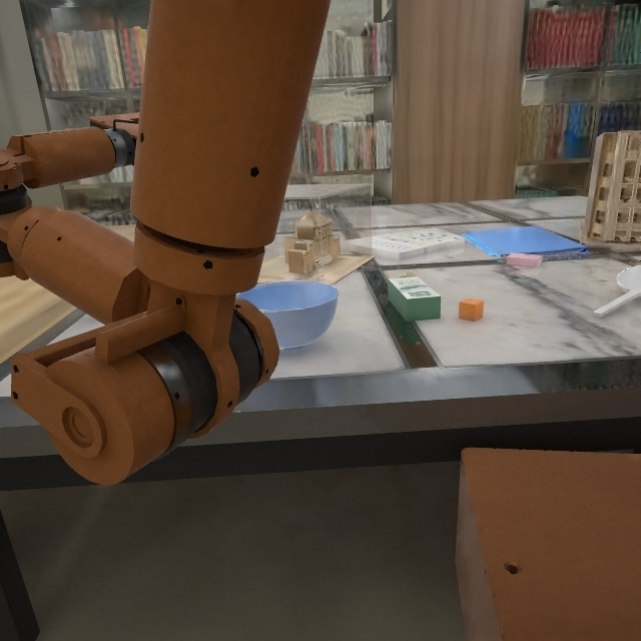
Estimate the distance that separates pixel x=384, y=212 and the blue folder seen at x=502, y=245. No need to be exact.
85 cm.

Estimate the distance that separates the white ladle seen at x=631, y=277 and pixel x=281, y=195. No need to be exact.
85 cm.

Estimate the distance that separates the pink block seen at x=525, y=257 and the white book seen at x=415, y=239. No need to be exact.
33 cm.

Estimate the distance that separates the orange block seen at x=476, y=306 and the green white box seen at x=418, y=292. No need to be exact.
9 cm.

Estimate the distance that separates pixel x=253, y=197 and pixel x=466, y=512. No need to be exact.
40 cm.

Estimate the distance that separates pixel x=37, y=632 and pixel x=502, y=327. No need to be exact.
81 cm.

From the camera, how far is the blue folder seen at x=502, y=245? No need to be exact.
126 cm.

